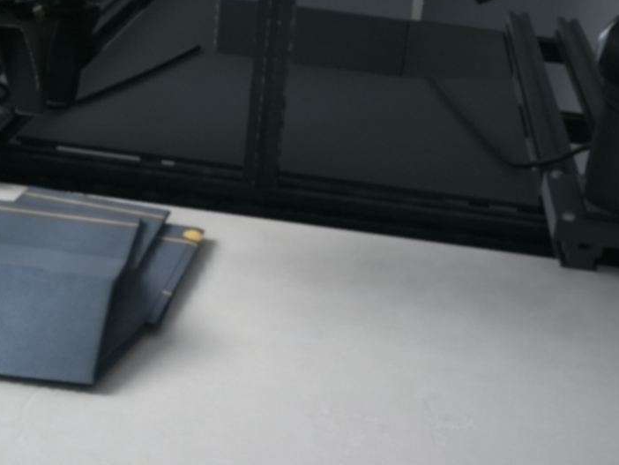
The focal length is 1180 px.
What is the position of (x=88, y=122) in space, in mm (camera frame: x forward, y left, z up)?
(1148, 215, 107)

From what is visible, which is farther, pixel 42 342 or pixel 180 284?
pixel 180 284

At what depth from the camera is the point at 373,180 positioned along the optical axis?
108.6 centimetres

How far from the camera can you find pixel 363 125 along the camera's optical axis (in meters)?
1.227

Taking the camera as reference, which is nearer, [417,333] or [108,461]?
[108,461]

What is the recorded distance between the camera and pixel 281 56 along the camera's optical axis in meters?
1.004

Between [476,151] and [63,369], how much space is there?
59.8cm

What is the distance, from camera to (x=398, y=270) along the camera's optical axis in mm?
913

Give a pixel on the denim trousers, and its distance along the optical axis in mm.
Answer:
(26,262), 797 mm

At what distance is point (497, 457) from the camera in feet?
2.273

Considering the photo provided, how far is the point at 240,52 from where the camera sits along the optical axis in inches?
55.66

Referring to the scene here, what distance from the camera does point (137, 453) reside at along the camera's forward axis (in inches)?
25.92

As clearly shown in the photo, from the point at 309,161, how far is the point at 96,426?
485mm

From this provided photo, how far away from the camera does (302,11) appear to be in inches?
54.58

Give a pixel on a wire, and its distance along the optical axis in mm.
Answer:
[460, 115], 1280 mm

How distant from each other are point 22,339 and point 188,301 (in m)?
0.139

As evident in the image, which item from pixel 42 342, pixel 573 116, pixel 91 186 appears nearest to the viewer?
pixel 42 342

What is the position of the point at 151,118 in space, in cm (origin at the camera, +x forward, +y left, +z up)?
(117.6, 15.8, 11.3)

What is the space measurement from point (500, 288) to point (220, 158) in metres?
0.319
